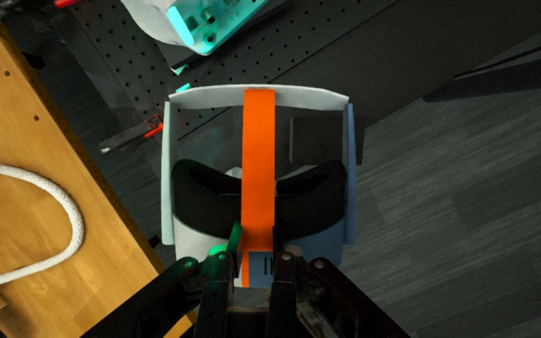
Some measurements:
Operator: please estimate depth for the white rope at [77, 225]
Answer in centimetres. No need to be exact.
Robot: 40
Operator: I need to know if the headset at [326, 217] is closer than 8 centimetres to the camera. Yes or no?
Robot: no
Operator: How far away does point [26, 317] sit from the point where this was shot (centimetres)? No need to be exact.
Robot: 46
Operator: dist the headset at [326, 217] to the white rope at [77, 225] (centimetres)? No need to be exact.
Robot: 47
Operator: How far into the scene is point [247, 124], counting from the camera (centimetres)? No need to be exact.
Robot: 17
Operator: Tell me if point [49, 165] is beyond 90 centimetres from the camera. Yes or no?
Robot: no
